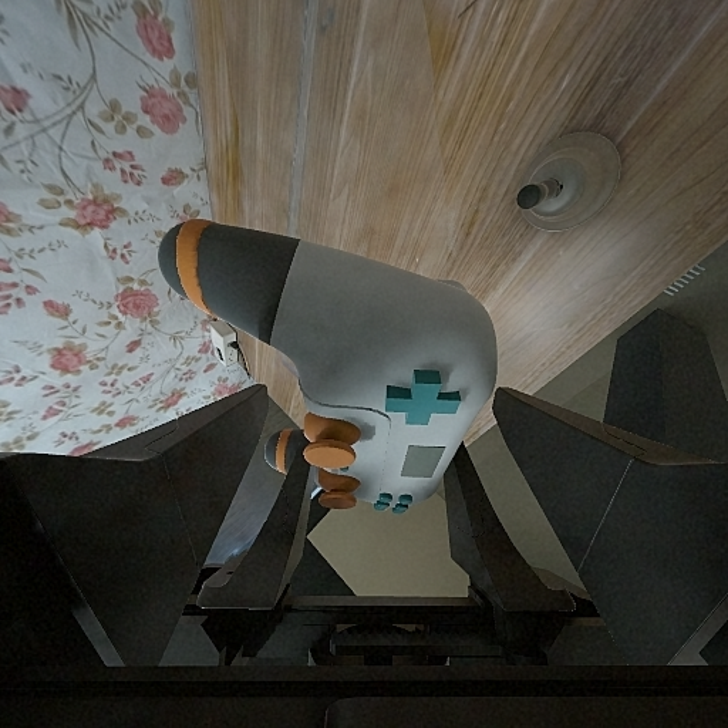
[request] Is the gripper more to the left than the bell is?
[reply] Yes.
[request] Test item: indicate whether point (538, 74) is located left or right of the gripper.
[reply] Right.
[request] Which way to point (641, 74) from the tool tip, left or right?
[reply] Right.
[request] How far are you from point (724, 219)? Measure from the fingertips.
[reply] Approx. 308 mm.
[request] In the direction the gripper is pointing, how far off is the bell?
[reply] Approx. 160 mm.
